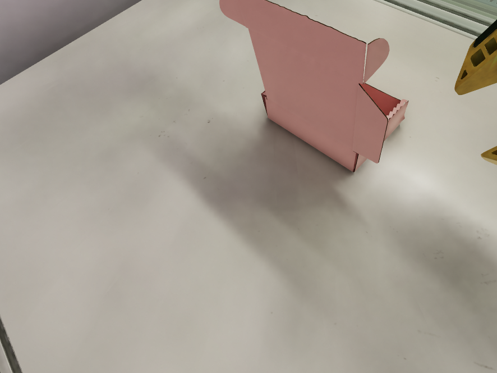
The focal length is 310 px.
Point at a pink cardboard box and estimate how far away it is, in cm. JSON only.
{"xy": [327, 95], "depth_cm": 31.2}
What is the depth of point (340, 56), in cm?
25.9
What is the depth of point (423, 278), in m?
0.316
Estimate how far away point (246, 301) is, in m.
0.327
